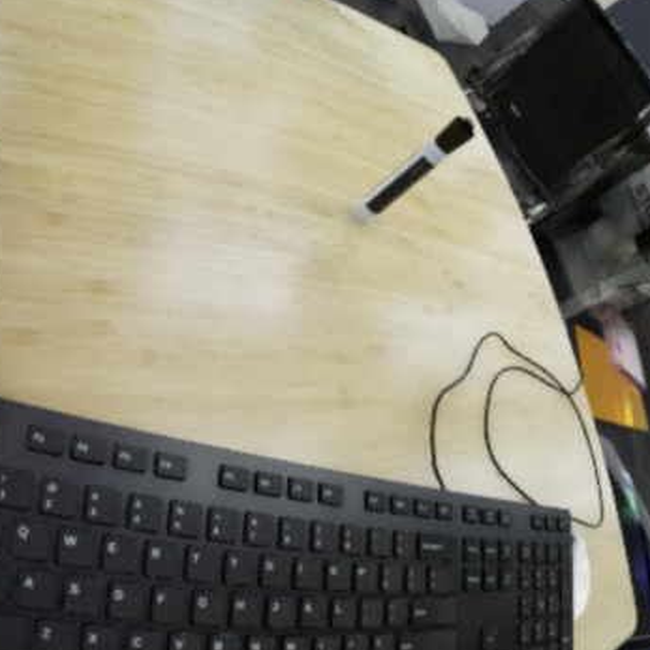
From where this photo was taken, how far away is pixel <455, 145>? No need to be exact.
around 0.38 meters
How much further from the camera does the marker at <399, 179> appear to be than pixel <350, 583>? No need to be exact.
around 0.13 meters
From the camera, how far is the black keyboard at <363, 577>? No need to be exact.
around 0.28 meters
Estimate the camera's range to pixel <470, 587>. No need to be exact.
around 0.33 meters
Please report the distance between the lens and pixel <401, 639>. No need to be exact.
around 0.28 meters
